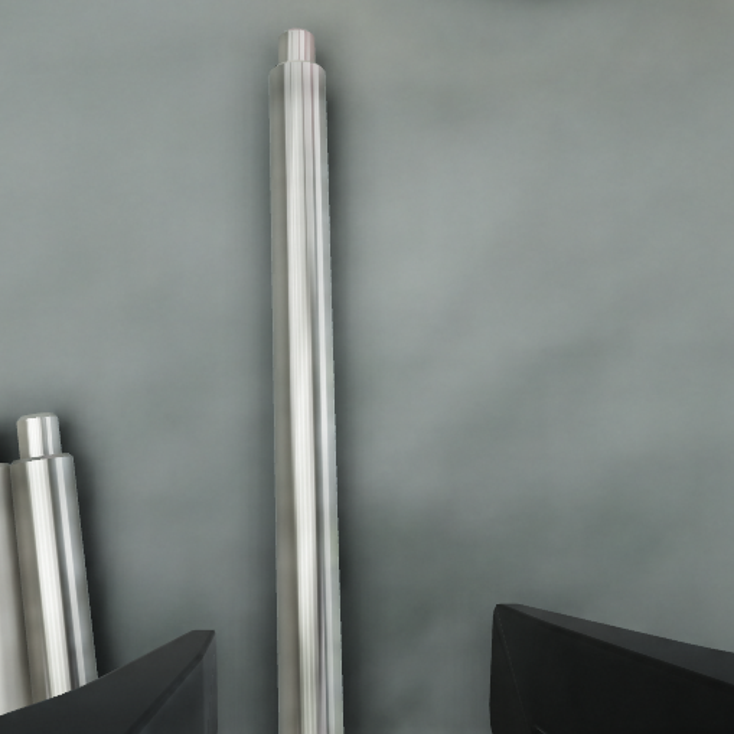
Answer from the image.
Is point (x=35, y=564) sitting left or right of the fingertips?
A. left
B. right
A.
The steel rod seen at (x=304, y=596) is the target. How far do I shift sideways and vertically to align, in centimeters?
Left: 0.5 centimeters, up: 0.4 centimeters.
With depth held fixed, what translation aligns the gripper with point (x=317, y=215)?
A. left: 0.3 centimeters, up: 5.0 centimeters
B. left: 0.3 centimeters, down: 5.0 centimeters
A.
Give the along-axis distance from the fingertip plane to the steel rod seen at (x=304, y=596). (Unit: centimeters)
0.9 centimeters.
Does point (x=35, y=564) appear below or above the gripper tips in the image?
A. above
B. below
A.
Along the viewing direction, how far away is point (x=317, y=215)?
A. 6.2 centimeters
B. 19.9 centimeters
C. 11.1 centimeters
C.
